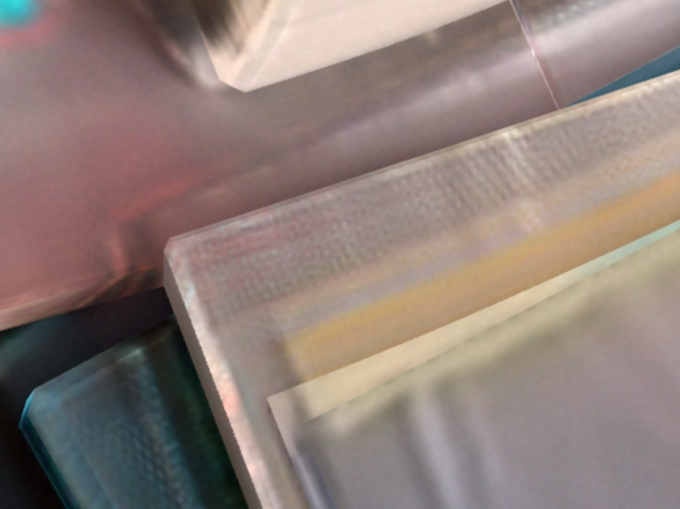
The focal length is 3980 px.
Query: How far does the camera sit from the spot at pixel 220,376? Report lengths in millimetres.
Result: About 586 mm from the camera.
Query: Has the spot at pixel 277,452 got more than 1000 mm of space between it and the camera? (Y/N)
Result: N
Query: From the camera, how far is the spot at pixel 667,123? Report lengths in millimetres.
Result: 607 mm, roughly.
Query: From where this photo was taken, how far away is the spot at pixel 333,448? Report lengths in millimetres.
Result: Roughly 580 mm.
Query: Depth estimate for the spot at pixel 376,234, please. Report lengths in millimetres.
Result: Somewhere near 595 mm.
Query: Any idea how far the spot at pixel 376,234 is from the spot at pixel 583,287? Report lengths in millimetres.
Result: It's about 32 mm.
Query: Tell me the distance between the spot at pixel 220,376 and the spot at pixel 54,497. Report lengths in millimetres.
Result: Straight line: 40 mm.
